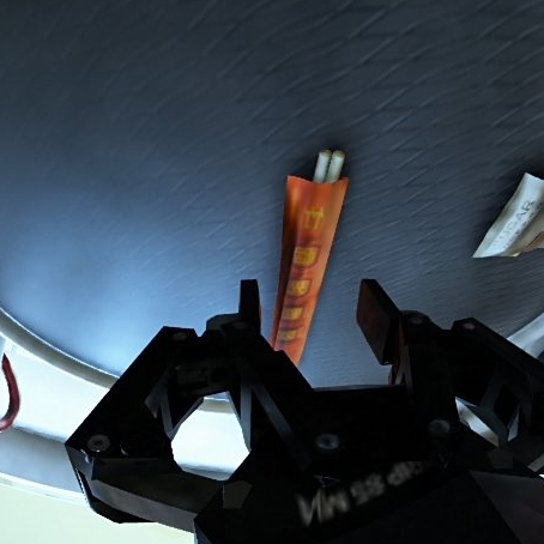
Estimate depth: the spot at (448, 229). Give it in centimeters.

The spot at (448, 229) sits about 18.4 cm away.

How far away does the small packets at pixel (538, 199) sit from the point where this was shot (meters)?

I'd say 0.154 m.

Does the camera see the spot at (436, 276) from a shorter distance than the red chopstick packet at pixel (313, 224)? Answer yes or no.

no

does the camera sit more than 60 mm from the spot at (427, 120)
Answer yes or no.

yes

